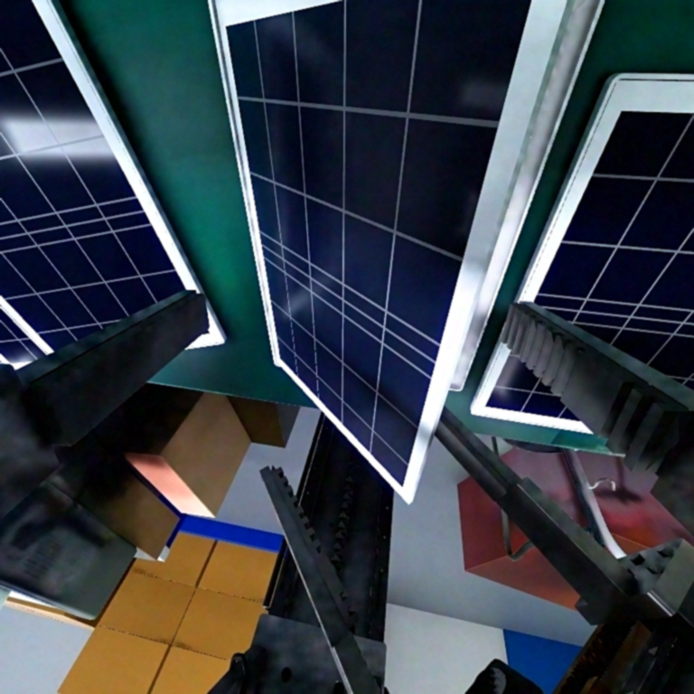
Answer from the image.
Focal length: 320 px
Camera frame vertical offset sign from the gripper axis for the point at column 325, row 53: up
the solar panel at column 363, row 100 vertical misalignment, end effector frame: 0.061 meters up
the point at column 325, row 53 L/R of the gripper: left
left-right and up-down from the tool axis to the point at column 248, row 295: 0.085 meters to the left / 0.036 meters down
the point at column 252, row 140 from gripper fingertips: 0.125 meters
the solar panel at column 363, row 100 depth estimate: 0.099 meters
